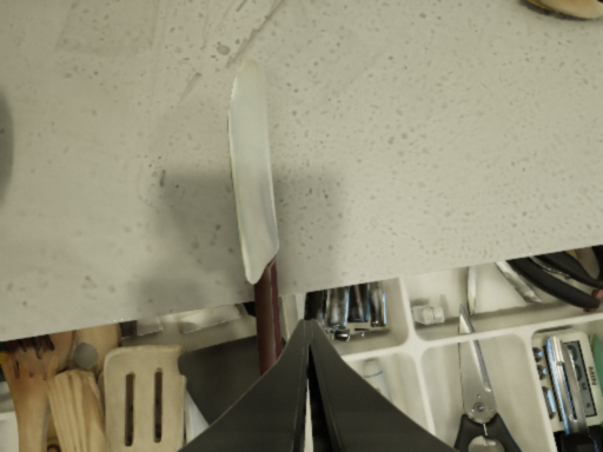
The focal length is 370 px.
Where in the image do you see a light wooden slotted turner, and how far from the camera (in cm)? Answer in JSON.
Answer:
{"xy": [145, 370], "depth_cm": 27.8}

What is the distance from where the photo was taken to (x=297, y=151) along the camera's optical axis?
211 mm

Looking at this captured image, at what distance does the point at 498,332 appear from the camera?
0.985 feet

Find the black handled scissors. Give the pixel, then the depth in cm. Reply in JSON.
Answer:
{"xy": [478, 403], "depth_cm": 30.0}

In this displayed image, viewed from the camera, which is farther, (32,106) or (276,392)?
(32,106)

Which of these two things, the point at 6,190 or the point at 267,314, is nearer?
the point at 267,314

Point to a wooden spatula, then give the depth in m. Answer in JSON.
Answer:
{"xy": [86, 431], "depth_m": 0.275}

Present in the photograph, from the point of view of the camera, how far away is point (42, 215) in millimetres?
205

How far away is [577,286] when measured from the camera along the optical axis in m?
0.35

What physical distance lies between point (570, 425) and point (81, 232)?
0.40 m

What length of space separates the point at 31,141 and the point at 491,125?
0.879 ft

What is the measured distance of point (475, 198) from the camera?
206mm

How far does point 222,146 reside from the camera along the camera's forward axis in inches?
8.34

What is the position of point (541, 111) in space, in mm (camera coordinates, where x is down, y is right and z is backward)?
(-67, 140, -215)

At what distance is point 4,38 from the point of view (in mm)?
224

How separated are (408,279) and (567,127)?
182 mm

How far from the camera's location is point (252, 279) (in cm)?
15.8

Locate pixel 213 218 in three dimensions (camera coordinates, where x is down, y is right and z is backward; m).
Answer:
(-0.004, -0.049, -0.205)

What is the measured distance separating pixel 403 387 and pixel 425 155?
21.9cm
